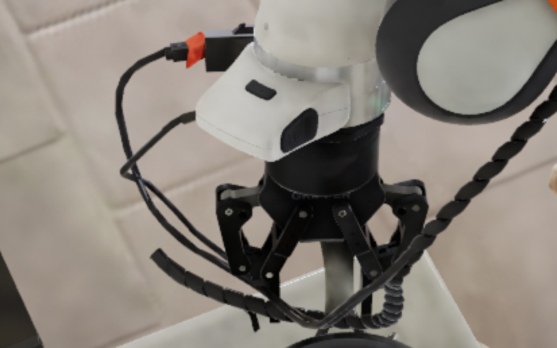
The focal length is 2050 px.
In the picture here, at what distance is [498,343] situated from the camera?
2.529 meters

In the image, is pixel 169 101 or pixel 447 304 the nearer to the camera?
pixel 447 304

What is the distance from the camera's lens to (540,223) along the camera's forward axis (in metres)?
2.619

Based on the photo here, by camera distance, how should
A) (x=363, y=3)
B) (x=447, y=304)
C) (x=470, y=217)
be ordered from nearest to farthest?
(x=363, y=3)
(x=447, y=304)
(x=470, y=217)

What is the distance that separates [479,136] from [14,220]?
0.614 metres

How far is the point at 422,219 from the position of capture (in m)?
1.354

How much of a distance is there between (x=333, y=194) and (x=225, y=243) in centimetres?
9.0

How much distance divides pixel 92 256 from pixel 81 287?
0.151 ft

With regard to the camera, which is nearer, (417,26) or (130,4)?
(417,26)

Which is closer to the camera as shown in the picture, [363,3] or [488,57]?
[488,57]

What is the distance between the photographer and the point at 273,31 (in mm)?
1257

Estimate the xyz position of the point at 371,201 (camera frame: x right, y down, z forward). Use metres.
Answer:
(0.061, 0.018, 1.347)

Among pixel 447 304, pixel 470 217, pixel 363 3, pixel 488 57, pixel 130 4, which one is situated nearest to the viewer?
pixel 488 57

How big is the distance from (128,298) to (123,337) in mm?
55

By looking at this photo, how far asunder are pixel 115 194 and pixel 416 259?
1450 millimetres

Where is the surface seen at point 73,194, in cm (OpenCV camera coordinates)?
(-26.4, 2.7, 263.6)

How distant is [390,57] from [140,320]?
1419 mm

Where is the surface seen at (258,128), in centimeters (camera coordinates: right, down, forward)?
(-1.2, -2.7, 123.9)

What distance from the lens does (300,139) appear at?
4.117ft

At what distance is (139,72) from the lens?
8.980 feet

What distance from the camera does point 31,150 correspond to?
8.762ft

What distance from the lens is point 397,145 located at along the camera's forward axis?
8.792ft

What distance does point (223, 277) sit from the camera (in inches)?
101.34
